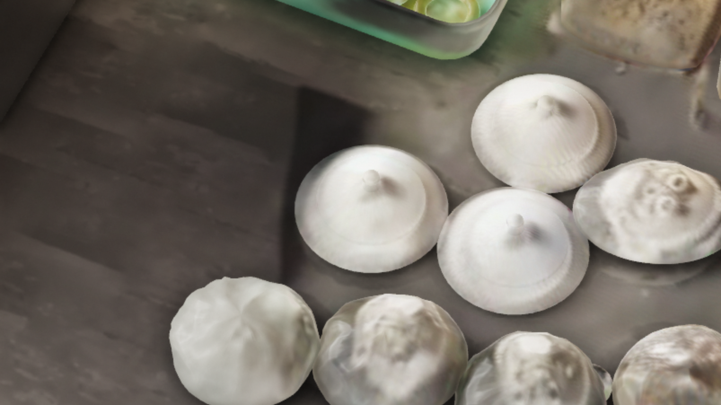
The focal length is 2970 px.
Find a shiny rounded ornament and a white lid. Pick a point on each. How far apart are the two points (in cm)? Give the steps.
Shiny rounded ornament: at (654, 392), depth ≈ 55.0 cm
White lid: at (519, 246), depth ≈ 57.6 cm
Offset in the image plane ≈ 3.7 cm
Depth offset = 57.6 − 55.0 = 2.6 cm
Straight-line distance = √(offset in the image plane² + depth offset²) = √(3.7² + 2.6²) = 4.5 cm
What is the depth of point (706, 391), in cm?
54.9
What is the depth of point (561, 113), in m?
0.59
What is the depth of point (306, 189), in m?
0.59
